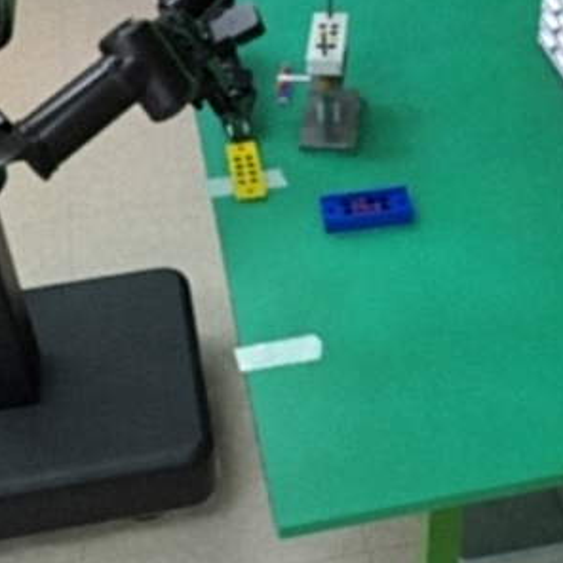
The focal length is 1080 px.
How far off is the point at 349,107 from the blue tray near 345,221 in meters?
Roughly 0.32 meters in a straight line.
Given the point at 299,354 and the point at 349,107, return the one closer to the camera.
It looks like the point at 299,354 is nearer.
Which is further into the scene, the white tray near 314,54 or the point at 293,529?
The white tray near 314,54, it's more distant.
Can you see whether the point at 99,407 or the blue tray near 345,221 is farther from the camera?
That would be the point at 99,407.
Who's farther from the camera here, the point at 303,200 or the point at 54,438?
The point at 54,438 lies farther out.
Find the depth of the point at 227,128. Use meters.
I'd estimate 1.96 meters.
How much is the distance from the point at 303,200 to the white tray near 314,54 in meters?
About 0.25 meters.
